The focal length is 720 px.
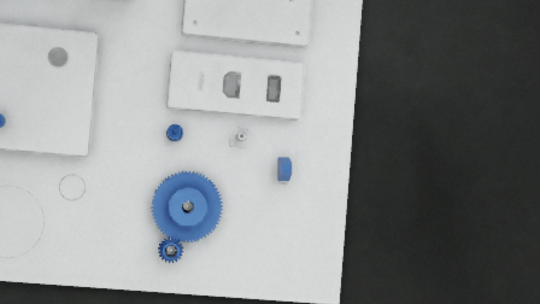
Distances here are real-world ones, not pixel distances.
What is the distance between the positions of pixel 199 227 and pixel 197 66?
0.139m

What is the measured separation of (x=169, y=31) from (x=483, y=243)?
0.344 meters

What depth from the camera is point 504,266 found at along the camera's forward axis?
677 mm

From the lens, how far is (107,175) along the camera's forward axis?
0.615 m

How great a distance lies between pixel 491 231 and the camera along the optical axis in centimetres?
67.7

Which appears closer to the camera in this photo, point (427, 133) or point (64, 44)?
point (64, 44)

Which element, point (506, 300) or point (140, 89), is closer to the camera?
point (140, 89)

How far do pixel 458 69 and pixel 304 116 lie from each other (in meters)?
0.152

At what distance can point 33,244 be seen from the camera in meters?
0.600

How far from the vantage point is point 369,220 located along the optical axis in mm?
658

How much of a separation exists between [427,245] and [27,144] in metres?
0.366

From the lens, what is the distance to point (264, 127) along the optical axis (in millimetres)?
640

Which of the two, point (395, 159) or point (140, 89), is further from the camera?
point (395, 159)

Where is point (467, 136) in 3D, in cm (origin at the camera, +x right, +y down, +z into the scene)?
(18.0, -1.3, 67.8)

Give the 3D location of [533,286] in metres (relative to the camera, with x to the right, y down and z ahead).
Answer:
(0.241, 0.124, 0.681)

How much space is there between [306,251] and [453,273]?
139mm

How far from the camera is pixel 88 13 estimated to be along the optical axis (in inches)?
24.41

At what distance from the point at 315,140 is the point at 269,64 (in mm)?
79

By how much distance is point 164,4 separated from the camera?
0.632 metres

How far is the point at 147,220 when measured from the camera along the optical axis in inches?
24.34

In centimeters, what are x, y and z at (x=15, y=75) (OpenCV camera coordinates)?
(-21.5, -6.5, 59.3)
